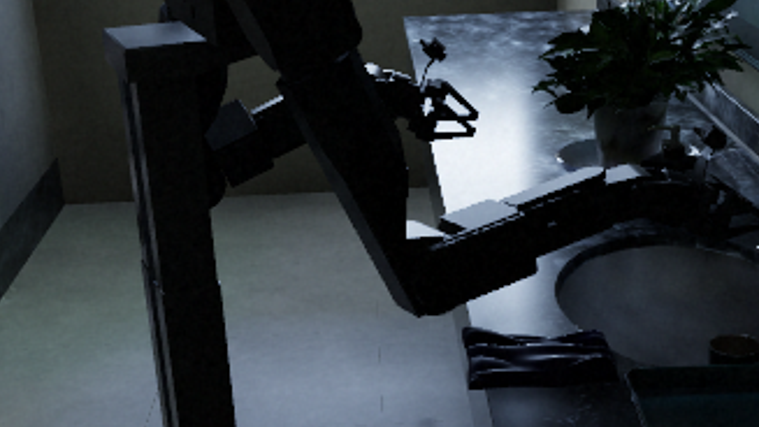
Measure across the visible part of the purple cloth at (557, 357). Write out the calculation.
True size ≈ 18.3 cm
Edge pixels: (466, 357), (614, 357)
Size in pixels = 614 - 466 = 148 px
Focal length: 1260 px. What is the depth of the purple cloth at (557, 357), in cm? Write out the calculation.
Distance from the camera = focal length · true size / size in pixels = 1260 · 18.3 / 148 = 155.8 cm
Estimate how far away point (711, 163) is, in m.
2.321
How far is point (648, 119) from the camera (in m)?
2.170
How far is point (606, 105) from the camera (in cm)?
217.2
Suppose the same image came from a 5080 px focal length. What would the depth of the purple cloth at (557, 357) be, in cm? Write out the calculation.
Distance from the camera = focal length · true size / size in pixels = 5080 · 18.3 / 148 = 628.1 cm
